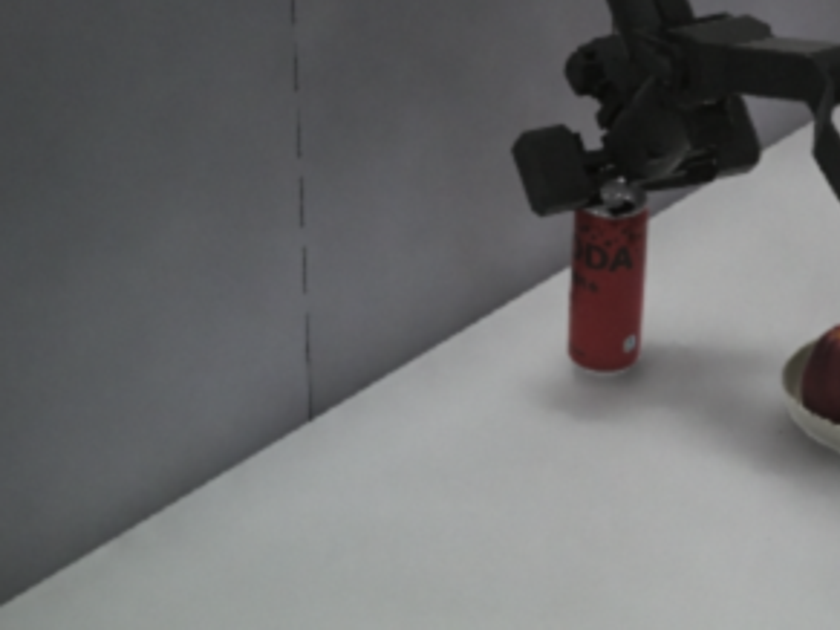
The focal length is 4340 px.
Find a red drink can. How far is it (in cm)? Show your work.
Position in the image: (601, 270)
Endpoints: (572, 275), (646, 279)
Span in pixels = √((646 − 572)² + (279 − 275)²) = 74 px
Real span ≈ 5.7 cm
Depth = focal length × real span / span in pixels = 4340 × 5.7 / 74 = 334.3 cm
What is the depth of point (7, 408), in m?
2.99
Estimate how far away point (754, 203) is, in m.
3.67
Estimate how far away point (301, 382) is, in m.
3.28
